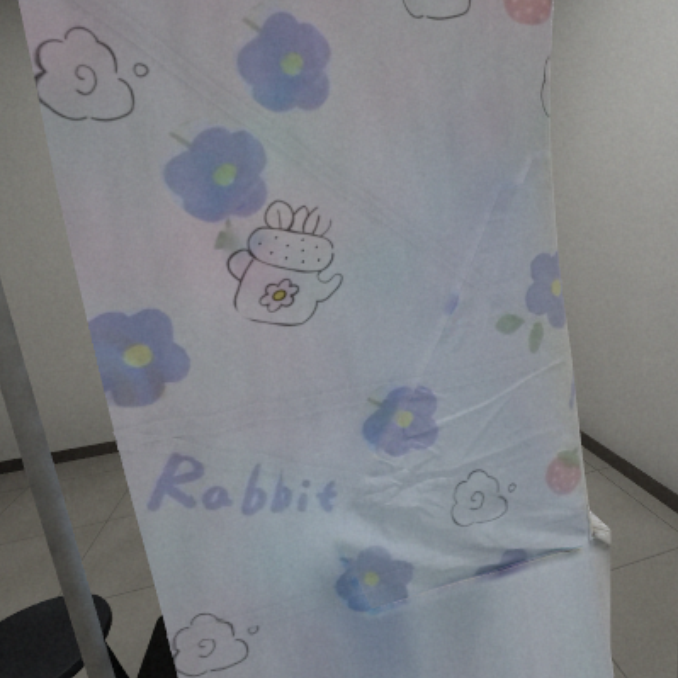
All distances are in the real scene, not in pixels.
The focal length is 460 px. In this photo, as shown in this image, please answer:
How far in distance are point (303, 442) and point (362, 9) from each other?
21.58 inches

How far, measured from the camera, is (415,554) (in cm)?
69.9

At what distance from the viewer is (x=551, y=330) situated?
0.665 metres

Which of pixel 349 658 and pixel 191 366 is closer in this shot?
pixel 191 366

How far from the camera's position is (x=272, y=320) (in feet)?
2.005

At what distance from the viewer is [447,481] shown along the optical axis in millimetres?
676

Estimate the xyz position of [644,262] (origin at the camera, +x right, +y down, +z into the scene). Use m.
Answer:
(1.317, -0.327, 1.713)

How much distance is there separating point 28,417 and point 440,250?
483 mm

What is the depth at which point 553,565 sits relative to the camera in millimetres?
726

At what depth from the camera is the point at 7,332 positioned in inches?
19.64

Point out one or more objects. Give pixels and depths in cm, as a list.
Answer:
- curtain (386, 175): 59.2 cm

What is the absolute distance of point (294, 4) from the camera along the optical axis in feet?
1.800

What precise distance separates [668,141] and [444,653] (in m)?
1.828

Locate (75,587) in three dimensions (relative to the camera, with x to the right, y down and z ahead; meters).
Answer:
(-0.256, 0.256, 0.555)

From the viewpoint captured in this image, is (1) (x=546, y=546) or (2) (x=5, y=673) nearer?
(1) (x=546, y=546)

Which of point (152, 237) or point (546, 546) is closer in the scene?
point (152, 237)

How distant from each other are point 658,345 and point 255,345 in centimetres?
181.6

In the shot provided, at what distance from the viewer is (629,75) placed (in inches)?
64.91
